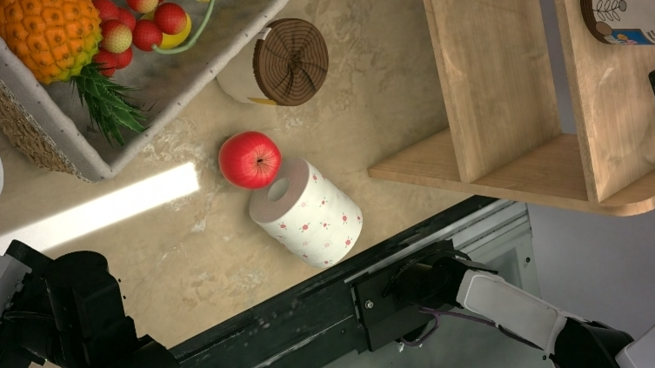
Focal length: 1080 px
What's the camera's distance to the point at 403,36 (centimetres)? No need to be exact. -> 164
What's the camera's distance to the point at 469,306 (centimetres)? No need to be exact. -> 152
Camera-to-red apple near 250,164 range (centimetres)? No need to be exact. -> 141
What's the camera's distance to the orange pineapple near 38,40 (centimetres)? No need to be exact. -> 110
Could you estimate how far the white toilet paper roll near 323,216 is from the camera (centimetres)? No need to be exact. -> 145
At what distance from the camera does the point at 297,321 appear (centimetres)? No need to be exact. -> 157
